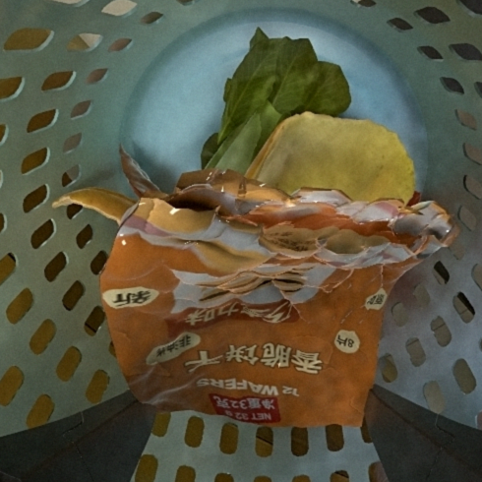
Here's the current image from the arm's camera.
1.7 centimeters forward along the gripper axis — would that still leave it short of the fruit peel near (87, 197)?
Yes

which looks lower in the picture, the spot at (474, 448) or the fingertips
In the picture, the spot at (474, 448) appears lower than the fingertips.

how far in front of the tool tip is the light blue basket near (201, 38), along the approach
Estimated 10.5 centimeters.

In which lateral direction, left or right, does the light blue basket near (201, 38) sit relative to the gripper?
Looks like left.

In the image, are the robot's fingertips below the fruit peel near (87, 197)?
Yes.

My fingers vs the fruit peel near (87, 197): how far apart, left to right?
From here, 7.2 centimeters to the left.

